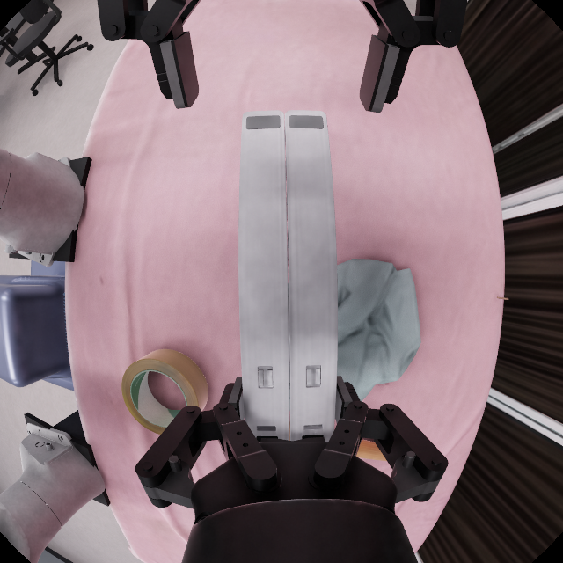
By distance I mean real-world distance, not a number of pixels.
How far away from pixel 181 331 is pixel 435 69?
24.96 inches

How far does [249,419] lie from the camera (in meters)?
0.156

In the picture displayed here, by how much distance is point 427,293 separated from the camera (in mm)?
319

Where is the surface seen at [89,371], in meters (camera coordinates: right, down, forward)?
(-0.304, 0.143, 0.315)

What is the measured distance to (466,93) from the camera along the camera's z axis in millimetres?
317

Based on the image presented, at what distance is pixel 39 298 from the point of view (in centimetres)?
37.6

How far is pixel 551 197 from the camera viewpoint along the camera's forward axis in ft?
0.981

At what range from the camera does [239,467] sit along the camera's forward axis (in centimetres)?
8.8

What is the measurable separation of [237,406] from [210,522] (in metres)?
0.093

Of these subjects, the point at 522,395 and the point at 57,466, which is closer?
the point at 57,466

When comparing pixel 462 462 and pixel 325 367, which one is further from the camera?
pixel 462 462

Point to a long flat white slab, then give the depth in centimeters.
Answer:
(258, 230), 15.8 centimeters

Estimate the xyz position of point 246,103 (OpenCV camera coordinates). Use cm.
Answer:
(-5.0, -25.9, 31.4)

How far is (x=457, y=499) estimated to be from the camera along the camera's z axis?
0.514m

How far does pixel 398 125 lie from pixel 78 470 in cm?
79.1

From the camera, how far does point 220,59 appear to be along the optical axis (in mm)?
312

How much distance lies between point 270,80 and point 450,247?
14.48 inches

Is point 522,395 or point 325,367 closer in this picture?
point 325,367
